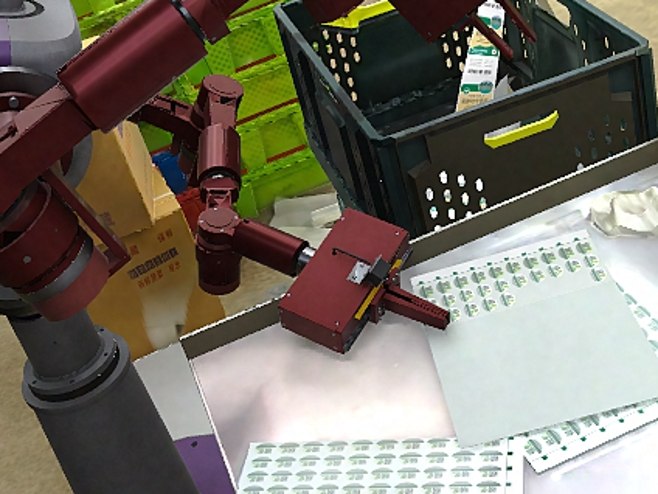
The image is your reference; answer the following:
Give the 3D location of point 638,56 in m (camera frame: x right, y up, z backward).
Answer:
(0.406, 0.250, -1.481)

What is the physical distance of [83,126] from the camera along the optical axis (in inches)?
39.01

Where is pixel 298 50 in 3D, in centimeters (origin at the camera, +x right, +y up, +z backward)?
(-4.9, 31.9, -180.5)

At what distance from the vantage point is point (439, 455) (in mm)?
1113

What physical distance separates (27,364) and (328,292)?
0.538 m

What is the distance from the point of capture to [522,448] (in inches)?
43.09

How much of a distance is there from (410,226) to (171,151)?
43.5 cm

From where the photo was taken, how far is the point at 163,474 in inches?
64.49

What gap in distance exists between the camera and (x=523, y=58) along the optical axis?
1975mm

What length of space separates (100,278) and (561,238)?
0.565 metres

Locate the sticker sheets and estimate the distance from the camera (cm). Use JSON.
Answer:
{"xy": [556, 443], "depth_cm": 108.9}

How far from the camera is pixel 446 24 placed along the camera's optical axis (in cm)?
140.9

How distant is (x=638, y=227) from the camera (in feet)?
4.319

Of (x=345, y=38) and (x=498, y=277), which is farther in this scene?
(x=345, y=38)

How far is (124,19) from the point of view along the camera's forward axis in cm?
98.7

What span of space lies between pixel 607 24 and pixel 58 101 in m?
0.868

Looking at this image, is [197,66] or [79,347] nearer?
[79,347]
